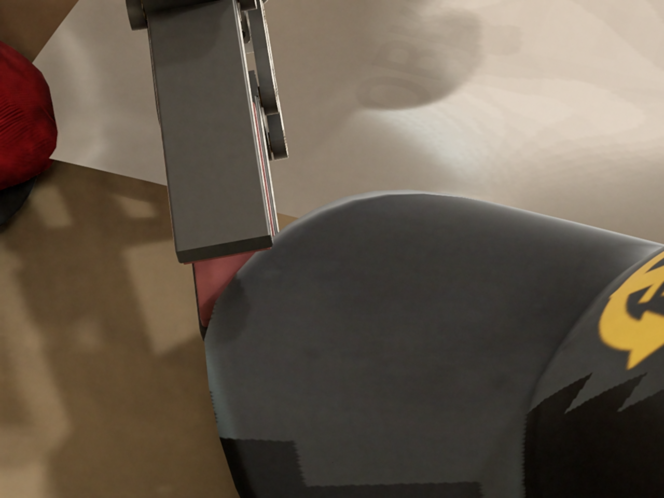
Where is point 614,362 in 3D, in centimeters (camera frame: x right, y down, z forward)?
(6.0, 2.4, 41.9)

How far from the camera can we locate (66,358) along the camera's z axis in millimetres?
529

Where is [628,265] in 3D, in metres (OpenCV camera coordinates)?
(0.072, 0.004, 0.477)

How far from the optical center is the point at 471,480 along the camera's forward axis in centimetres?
43.7

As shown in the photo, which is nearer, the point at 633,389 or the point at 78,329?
the point at 633,389

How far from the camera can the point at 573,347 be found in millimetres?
437

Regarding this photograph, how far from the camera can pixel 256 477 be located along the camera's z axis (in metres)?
0.45

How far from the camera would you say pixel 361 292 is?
47.1 centimetres

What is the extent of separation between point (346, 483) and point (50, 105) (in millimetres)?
210

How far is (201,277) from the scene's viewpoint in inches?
19.45

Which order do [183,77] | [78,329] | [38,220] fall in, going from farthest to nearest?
[38,220], [78,329], [183,77]

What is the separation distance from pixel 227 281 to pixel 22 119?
0.418ft

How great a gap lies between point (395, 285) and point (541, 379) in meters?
0.05

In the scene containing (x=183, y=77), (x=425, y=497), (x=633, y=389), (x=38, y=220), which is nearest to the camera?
(x=633, y=389)

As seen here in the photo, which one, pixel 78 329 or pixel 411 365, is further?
pixel 78 329

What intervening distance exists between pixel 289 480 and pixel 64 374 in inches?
3.84

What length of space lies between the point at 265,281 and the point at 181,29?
0.07 metres

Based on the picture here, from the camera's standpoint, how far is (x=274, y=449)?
45.4 centimetres

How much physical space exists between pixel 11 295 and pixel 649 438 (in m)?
0.21

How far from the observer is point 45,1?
2.198 ft

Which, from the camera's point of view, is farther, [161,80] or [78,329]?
[78,329]

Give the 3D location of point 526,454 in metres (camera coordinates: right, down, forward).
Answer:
(0.043, 0.045, 0.434)

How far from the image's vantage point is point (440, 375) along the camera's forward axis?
0.45 m
